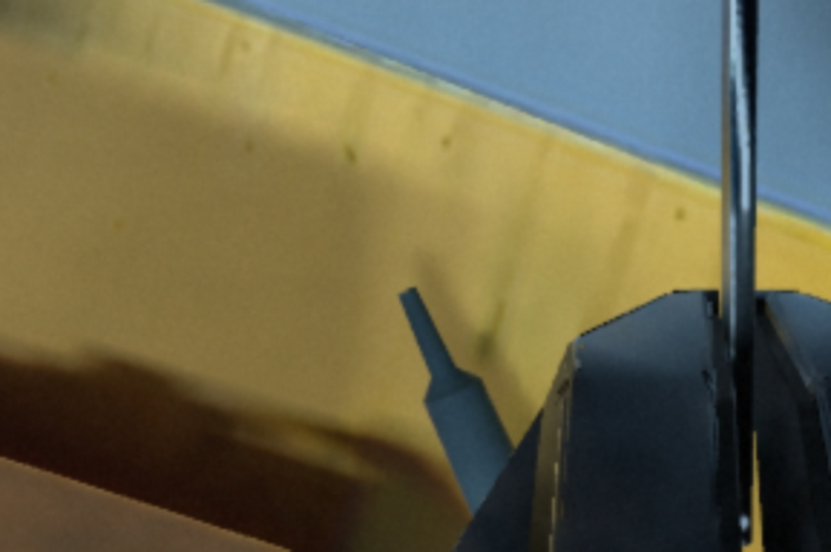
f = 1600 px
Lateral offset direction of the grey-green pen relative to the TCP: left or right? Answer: Left
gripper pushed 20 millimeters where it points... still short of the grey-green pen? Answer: Yep
